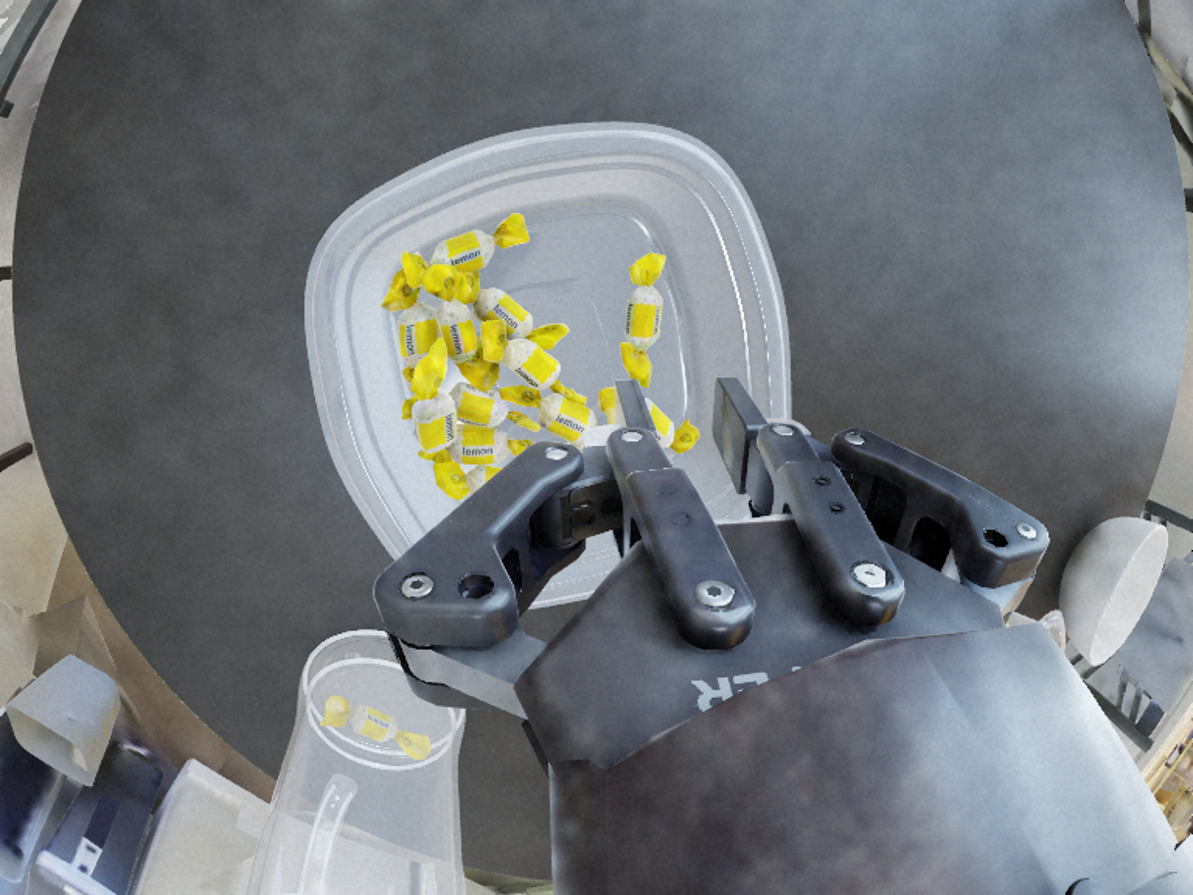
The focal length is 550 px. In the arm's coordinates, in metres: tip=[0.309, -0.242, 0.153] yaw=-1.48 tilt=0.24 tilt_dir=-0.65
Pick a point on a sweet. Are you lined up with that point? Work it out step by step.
Sweet: at (648, 302)
Going straight down, the gripper lands at: (615, 366)
Gap right in the picture ≈ 0.011 m
Gap up in the picture ≈ 0.030 m
Picture right, in the arm's axes = (cos(yaw), sin(yaw)) = (cos(-1.48), sin(-1.48)) = (0.091, -0.996)
Picture up, in the arm's axes = (-sin(yaw), cos(yaw)) = (0.996, 0.091)
Move = gap right × picture right + gap up × picture up = 0.011 × (0.091, -0.996) + 0.030 × (0.996, 0.091) = (0.031, -0.008) m
Target = tip + move = (0.309, -0.242) + (0.031, -0.008) = (0.340, -0.250) m
Length of the move = √(0.031² + (-0.008)²) = 0.032 m
Lined up (within 0.02 m)? 0.032 ≥ 0.02, so no
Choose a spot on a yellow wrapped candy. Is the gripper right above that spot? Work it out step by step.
Yellow wrapped candy: at (479, 250)
Going straight down, the gripper lands at: (615, 366)
Gap right in the picture ≈ -0.058 m
Gap up in the picture ≈ 0.055 m
Picture right, in the arm's axes = (cos(yaw), sin(yaw)) = (cos(-1.48), sin(-1.48)) = (0.091, -0.996)
Picture up, in the arm's axes = (-sin(yaw), cos(yaw)) = (0.996, 0.091)
Move = gap right × picture right + gap up × picture up = -0.058 × (0.091, -0.996) + 0.055 × (0.996, 0.091) = (0.050, 0.063) m
Target = tip + move = (0.309, -0.242) + (0.050, 0.063) = (0.359, -0.179) m
Length of the move = √(0.050² + 0.063²) = 0.080 m
Lined up (within 0.02 m)? 0.080 ≥ 0.02, so no
